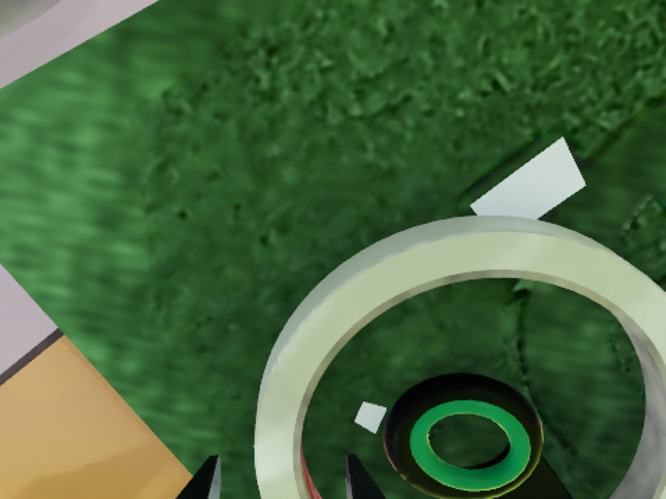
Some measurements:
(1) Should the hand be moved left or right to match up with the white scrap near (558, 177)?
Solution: right
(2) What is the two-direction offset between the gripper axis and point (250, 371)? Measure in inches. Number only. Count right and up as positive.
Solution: (-0.3, 0.5)
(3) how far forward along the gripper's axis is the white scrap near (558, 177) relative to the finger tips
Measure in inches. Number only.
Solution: 0.6
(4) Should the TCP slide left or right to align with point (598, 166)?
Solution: right
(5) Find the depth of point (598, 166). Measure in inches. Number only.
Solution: 5.7
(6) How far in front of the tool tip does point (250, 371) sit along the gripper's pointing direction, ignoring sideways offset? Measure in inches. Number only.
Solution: 0.7
